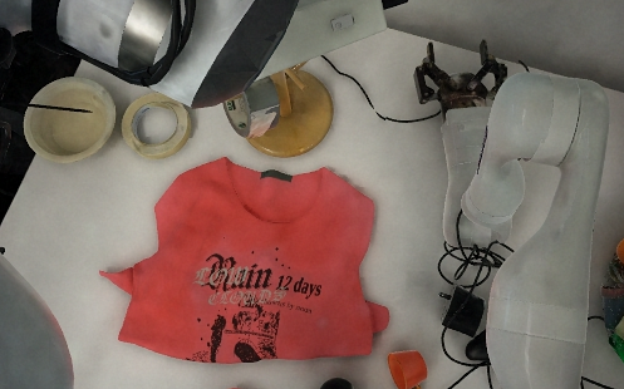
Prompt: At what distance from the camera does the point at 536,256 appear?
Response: about 54.4 centimeters

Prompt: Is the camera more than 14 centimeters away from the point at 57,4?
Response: yes

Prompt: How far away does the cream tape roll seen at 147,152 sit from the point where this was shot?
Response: about 95.8 centimeters

